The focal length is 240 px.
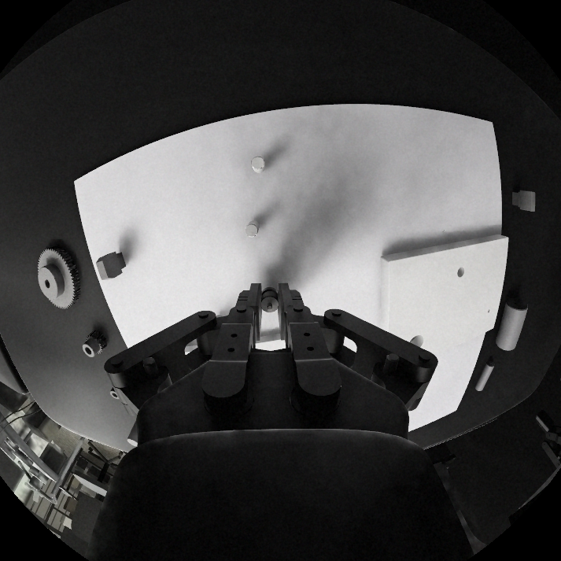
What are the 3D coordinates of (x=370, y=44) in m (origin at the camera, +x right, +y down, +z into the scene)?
(0.073, -0.187, 0.110)

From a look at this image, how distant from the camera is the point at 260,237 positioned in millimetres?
157

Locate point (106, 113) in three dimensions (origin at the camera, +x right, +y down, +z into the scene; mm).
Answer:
(-140, -134, 119)

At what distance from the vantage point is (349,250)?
0.163 metres

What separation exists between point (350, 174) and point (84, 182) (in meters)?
0.206

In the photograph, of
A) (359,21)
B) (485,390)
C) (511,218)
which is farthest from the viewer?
(485,390)

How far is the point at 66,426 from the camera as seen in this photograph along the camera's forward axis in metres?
0.261

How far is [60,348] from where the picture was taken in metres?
0.193

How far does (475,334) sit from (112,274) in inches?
13.09

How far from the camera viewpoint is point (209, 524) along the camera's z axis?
0.56 inches

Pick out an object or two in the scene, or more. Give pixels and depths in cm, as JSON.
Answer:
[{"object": "thick grey cylinder", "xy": [511, 327], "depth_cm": 18.4}, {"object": "small toothed ring", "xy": [98, 345], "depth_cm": 17.7}, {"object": "large grey gear", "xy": [52, 264], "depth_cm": 14.7}, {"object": "office cart", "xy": [79, 441], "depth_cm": 77.5}, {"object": "grey block", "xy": [523, 203], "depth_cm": 14.0}]

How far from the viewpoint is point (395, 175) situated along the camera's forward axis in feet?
0.477

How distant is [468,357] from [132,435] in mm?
400

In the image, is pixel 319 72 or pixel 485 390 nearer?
pixel 319 72

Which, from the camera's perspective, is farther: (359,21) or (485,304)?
(485,304)

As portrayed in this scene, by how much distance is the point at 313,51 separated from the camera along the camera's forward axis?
0.115 meters

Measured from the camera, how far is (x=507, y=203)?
158mm

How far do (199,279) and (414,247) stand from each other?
0.546 feet
